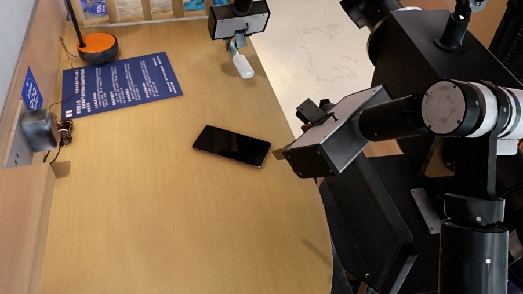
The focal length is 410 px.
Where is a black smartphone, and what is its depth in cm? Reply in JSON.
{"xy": [247, 156], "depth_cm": 89.5}
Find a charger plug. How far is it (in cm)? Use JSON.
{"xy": [42, 127], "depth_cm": 75.1}
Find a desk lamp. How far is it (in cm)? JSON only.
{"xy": [95, 52], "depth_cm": 108.9}
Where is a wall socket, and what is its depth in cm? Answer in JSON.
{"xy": [20, 138], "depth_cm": 73.3}
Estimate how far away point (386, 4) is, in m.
1.20
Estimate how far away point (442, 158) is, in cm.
86.1
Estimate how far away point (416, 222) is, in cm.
136.6
